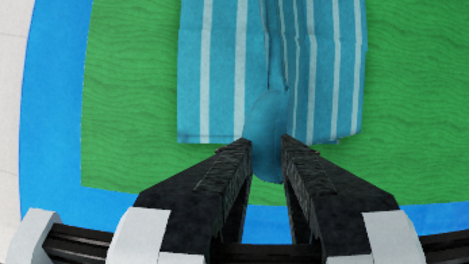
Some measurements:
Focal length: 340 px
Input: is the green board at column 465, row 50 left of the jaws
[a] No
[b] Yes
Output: a
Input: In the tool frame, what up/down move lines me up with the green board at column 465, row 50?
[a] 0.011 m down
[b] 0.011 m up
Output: a
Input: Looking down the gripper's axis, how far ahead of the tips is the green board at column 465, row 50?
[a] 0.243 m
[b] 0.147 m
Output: b
